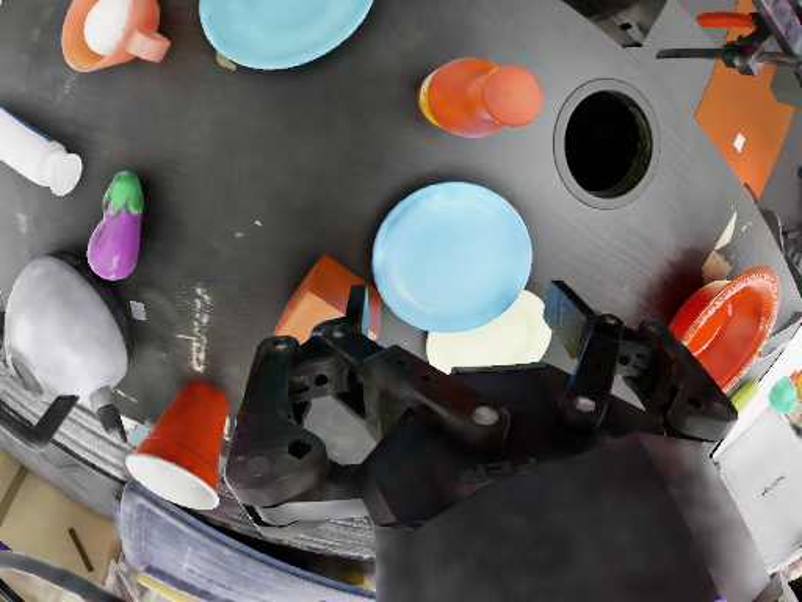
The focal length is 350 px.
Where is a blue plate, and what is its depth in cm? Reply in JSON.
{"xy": [480, 243], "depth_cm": 20.8}
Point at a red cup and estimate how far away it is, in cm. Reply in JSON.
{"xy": [196, 431], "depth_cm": 22.5}
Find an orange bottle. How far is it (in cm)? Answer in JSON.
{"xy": [440, 85], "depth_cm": 10.5}
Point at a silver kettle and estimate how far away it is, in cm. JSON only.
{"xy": [57, 320], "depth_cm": 16.5}
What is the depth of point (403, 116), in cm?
17.2
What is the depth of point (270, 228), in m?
0.204
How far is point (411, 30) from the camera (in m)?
0.146
